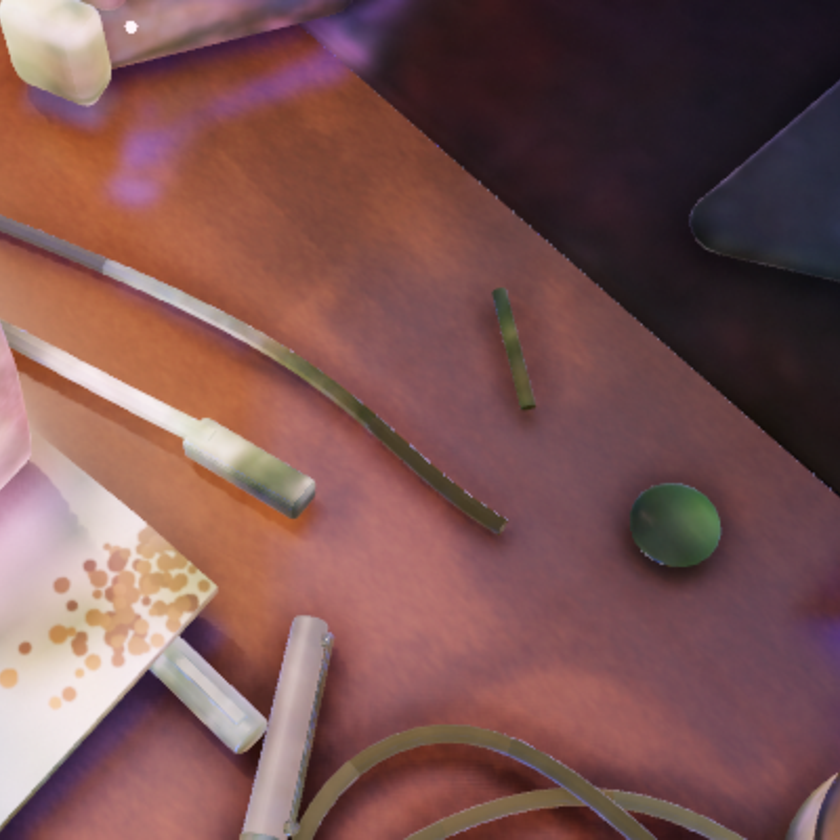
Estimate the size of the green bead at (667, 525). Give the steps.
True span ≈ 2.1 cm
Edge pixels: (630, 525), (719, 525)
Apparent span = 719 − 630 = 89 px
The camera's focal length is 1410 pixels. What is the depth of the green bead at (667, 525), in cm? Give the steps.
Distance from the camera = focal length × true span / apparent span = 1410 × 2.1 / 89 = 33.3 cm
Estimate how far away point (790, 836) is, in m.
0.300
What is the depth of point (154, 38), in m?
0.407
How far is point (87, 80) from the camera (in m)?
0.395
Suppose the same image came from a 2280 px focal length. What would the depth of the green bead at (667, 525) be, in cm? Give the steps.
Distance from the camera = focal length × true span / apparent span = 2280 × 2.1 / 89 = 53.8 cm
